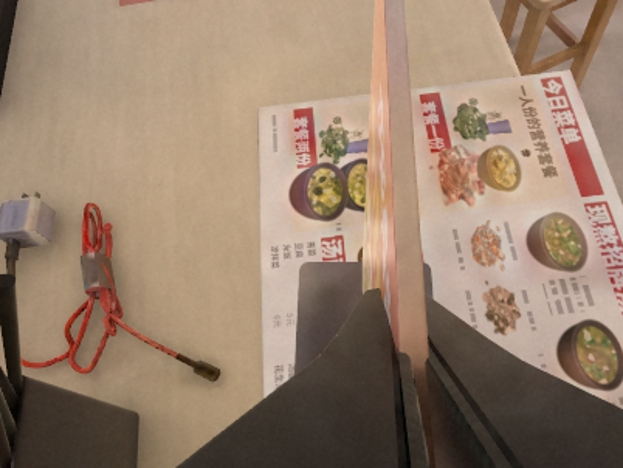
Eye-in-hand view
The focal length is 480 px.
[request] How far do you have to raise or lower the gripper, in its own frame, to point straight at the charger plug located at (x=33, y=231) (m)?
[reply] down by 0.118
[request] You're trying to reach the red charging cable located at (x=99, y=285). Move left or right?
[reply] left
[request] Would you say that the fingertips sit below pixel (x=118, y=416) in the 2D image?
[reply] no
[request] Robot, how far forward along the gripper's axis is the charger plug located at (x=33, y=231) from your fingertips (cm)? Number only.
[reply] 28.1
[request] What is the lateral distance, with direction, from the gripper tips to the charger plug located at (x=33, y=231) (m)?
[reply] left by 0.262
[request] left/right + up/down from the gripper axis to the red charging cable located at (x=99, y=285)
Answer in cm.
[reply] left by 19.8 and down by 14.5
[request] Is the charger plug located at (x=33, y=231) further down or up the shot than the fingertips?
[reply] up
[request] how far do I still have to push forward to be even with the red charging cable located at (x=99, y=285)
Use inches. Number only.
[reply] 9.6
